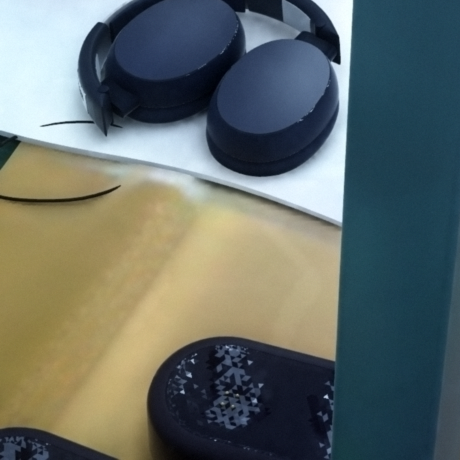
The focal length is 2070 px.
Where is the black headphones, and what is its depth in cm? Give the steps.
Pixel: (178, 31)
Edges: (90, 31), (339, 100)
Size in pixels = √((339 - 90)² + (100 - 31)²) = 258 px
Real size ≈ 17.6 cm
Depth = focal length · real size / size in pixels = 2070 · 17.6 / 258 = 141.2 cm
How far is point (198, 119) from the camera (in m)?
1.35
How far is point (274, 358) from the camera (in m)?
1.16
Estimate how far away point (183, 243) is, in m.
1.28
